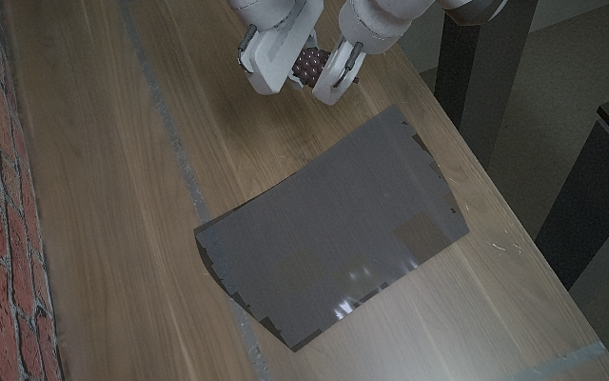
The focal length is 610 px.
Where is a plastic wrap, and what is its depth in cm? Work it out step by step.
Pixel: (346, 247)
Endpoints: (232, 299), (434, 161)
Span in the image = sqrt((434 - 232)^2 + (299 - 161)^2) = 245 px
Real span: about 41.3 cm
Distance from the camera = focal length * real span / span in the image = 610 * 41.3 / 245 = 102.8 cm
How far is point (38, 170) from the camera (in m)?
1.120
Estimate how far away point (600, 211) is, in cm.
116.0
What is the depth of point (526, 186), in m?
1.992
